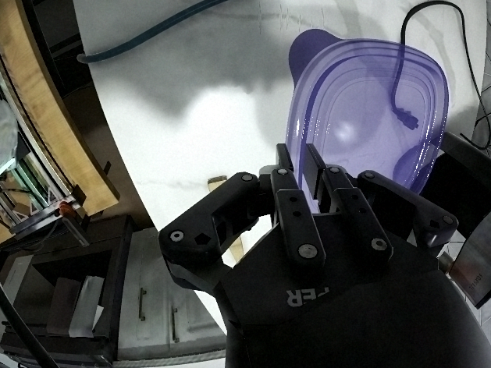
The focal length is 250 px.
the loose black cord @ x=403, y=33 above/below tool axis (wrist cam) - up 107 millimeters
the loose black cord @ x=403, y=33 side-to-side offset from the jaws - right 168 millimeters
gripper tip distance to the dark teal cable @ x=173, y=21 - 145 millimeters
